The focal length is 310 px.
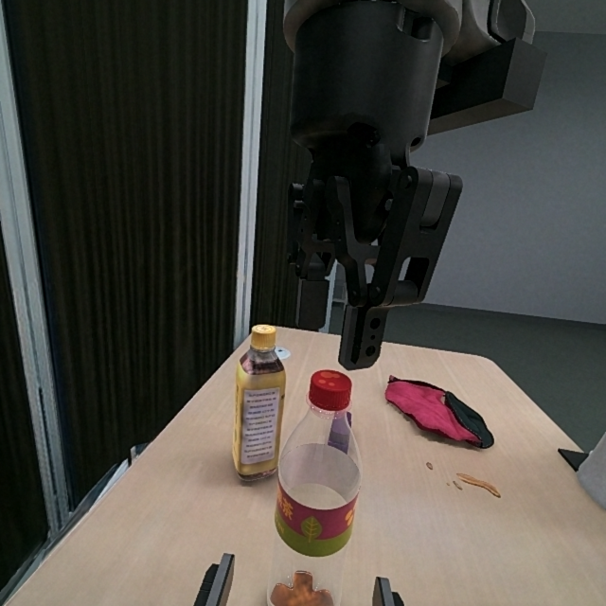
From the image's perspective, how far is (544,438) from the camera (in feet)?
1.809

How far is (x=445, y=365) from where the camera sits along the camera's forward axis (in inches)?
31.78

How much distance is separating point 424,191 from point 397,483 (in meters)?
0.432

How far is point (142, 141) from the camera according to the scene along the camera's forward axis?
2.223ft

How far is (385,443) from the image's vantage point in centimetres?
50.0

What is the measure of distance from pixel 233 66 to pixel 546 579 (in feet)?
3.535

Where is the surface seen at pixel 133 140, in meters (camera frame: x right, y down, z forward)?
(-0.368, -0.354, 0.666)

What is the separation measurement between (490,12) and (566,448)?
0.662 metres

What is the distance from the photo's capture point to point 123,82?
0.630m

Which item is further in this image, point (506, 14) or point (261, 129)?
point (261, 129)

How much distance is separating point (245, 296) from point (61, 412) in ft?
1.784

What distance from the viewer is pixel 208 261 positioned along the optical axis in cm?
85.9

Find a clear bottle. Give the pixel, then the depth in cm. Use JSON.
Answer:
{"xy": [306, 533], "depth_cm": 21.2}

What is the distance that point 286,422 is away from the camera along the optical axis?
20.70 inches

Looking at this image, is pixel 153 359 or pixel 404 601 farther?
pixel 153 359

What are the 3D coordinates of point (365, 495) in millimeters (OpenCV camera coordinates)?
(81, 252, 401)

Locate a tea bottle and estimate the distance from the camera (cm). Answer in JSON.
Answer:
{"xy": [258, 436], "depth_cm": 38.3}

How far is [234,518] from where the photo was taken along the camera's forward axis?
1.163ft

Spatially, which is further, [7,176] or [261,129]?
[261,129]
